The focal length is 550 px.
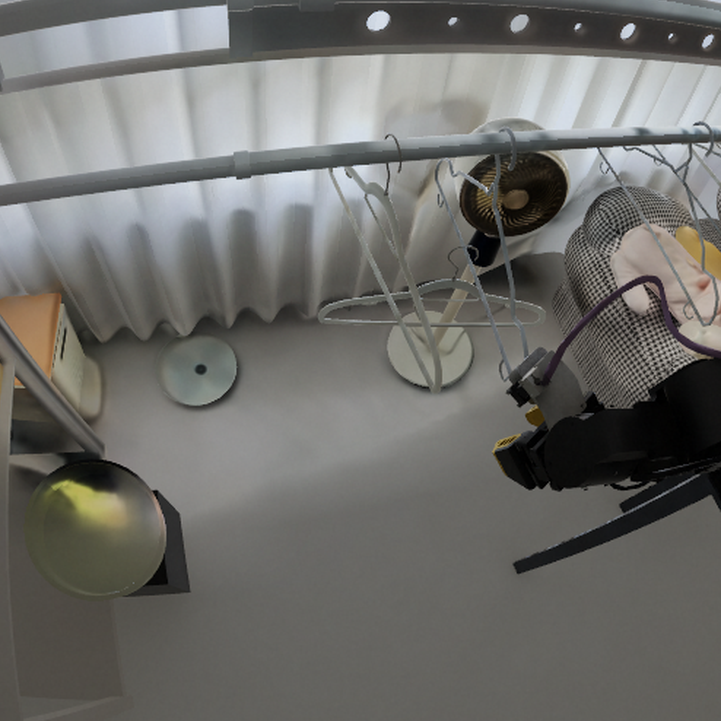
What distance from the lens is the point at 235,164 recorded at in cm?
50.6

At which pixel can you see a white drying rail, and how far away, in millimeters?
(295, 18), 315 millimeters

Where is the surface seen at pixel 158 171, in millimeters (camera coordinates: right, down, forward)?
(-203, -182, 493)

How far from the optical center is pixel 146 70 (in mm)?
586

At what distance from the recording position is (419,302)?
0.602 meters

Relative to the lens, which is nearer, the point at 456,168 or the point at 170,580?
the point at 456,168

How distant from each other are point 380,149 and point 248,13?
254mm

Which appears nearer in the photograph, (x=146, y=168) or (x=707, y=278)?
(x=146, y=168)

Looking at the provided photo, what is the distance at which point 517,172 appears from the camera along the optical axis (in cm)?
107.3

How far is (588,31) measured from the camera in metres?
0.372

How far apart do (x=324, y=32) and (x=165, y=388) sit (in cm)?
166.2

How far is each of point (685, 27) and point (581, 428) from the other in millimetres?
382

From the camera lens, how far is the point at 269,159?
0.514 metres

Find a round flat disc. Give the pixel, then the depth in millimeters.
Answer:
(206, 358), 1896 millimeters

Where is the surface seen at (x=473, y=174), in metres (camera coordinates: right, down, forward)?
(0.241, -0.384, 1.080)

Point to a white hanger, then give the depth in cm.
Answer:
[418, 305], 60.3 cm

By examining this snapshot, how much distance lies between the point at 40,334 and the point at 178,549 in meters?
0.766

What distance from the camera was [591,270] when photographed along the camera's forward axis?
1.657m

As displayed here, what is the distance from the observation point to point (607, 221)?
158.9cm

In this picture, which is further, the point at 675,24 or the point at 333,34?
the point at 675,24
